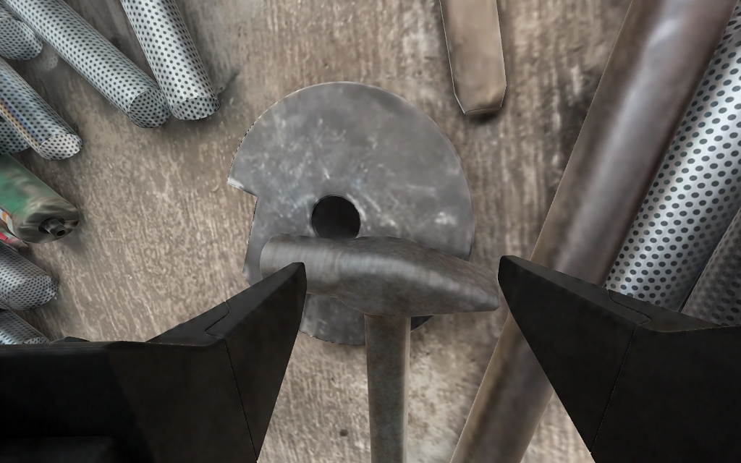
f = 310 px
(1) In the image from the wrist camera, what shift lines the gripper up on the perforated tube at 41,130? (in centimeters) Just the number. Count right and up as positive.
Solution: -34.0, 3.5
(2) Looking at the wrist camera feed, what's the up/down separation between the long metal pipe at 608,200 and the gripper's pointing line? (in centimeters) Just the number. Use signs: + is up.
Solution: 0.7
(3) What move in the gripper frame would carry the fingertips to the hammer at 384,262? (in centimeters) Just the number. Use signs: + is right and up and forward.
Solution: -0.4, -1.8, 4.3
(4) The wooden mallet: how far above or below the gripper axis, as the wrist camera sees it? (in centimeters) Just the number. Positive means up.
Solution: 8.5
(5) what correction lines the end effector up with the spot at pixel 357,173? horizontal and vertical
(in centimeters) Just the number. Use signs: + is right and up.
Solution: -2.0, 1.6
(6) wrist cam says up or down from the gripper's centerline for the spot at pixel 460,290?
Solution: down
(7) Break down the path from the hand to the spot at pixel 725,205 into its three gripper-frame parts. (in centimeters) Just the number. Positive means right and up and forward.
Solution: 17.5, 0.8, 5.5
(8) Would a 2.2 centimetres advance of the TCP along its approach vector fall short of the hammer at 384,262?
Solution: Yes
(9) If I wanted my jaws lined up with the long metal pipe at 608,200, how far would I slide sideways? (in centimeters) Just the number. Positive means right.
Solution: 12.3
